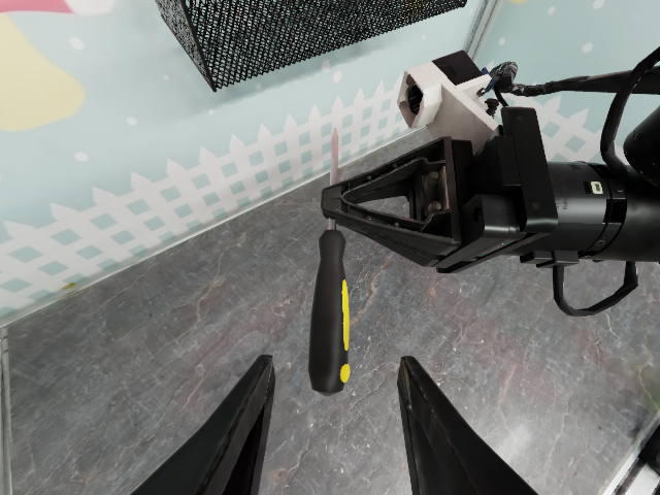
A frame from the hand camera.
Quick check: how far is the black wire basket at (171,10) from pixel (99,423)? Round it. 54 cm.
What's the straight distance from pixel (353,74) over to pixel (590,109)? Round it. 50 cm.
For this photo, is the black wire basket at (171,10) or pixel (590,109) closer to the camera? The black wire basket at (171,10).
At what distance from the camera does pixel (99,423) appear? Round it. 39 cm.
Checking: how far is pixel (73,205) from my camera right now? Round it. 42 cm.
